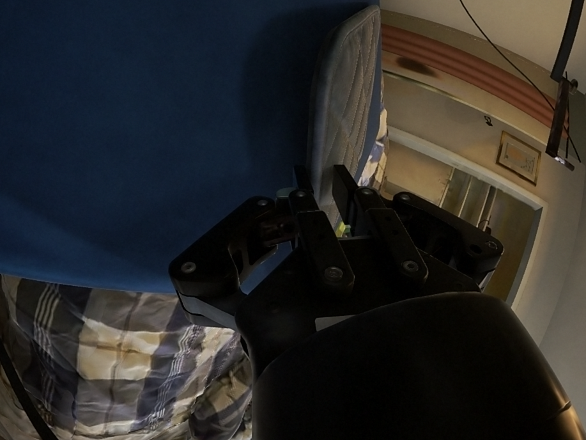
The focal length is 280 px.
Q1. How far from the camera would you say the spot at (202, 421) is in centimeters? Format: JSON
A1. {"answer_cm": 68.7}

Q2. Which is nearer to the camera, would you say: the spot at (255, 220) or the spot at (59, 286)? Format: JSON
A2. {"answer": "spot at (255, 220)"}

Q3. Which of the spot at (216, 93) and the spot at (54, 358) is the camera farther from? Format: JSON
A3. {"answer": "spot at (54, 358)"}

Q4. Tell me: the spot at (66, 239) or the spot at (82, 306), which is nearer the camera? Format: JSON
A4. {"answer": "spot at (66, 239)"}

